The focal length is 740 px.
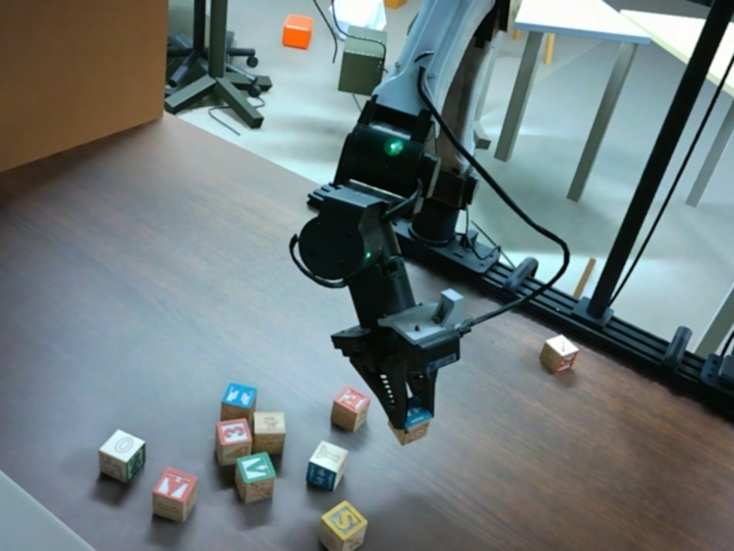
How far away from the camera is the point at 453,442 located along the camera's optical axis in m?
0.79

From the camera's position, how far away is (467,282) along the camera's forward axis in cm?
103.2

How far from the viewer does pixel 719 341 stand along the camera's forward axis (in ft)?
6.77

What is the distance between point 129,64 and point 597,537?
969 mm

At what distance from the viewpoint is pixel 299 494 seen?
0.70 metres

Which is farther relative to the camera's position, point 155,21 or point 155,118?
point 155,118

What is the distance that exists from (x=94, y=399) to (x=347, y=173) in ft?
1.16

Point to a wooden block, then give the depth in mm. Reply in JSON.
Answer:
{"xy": [274, 431], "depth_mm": 719}

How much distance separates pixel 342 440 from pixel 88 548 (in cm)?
54.2

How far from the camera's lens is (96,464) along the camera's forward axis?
2.270ft

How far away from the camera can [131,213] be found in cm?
104.5

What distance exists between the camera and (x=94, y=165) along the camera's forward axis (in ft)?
3.72

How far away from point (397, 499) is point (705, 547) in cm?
30.6

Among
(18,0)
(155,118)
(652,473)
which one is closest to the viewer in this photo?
(652,473)

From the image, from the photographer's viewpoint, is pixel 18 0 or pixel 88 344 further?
pixel 18 0

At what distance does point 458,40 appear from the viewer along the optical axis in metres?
0.69

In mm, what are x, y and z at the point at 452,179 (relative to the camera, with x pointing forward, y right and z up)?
(951, 110, 123)

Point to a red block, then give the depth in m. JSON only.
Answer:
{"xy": [232, 434], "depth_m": 0.709}

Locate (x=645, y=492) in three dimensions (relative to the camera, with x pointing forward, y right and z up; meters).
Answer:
(0.773, 0.291, -0.227)
